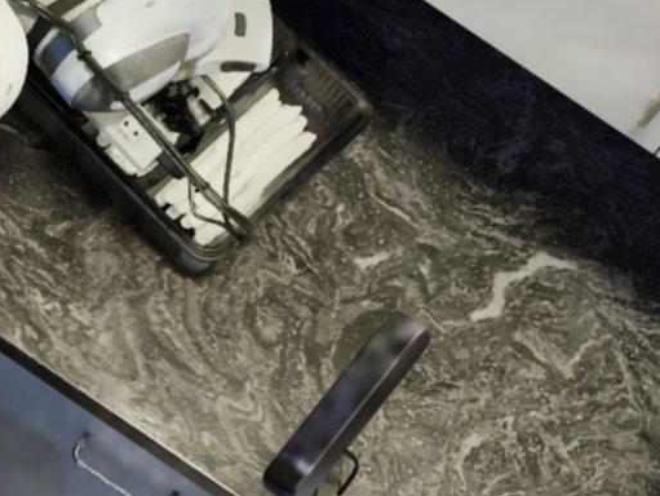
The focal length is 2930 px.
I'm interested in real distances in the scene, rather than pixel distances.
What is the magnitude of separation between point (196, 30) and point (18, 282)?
1.331 ft

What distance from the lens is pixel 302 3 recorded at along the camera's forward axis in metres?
2.852

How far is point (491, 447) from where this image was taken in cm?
274.2

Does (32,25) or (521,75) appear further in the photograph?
(521,75)

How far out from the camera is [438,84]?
2854mm

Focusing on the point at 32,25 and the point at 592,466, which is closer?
the point at 32,25

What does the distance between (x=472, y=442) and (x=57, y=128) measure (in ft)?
1.590

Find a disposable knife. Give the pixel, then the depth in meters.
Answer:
[283,137], 2.753 meters

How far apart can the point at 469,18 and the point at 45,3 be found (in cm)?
34.1

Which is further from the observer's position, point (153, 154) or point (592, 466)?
point (592, 466)

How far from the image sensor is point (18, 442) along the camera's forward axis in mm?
2937

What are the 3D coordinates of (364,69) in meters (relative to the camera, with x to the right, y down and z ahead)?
(0.034, -0.174, 2.843)

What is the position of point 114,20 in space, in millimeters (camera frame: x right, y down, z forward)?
(-173, -183, 2346)

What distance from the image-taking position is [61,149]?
107.75 inches

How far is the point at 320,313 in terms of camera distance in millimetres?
2749

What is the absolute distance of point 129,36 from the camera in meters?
2.347

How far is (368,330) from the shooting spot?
2.754 metres

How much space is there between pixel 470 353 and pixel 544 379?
75 mm
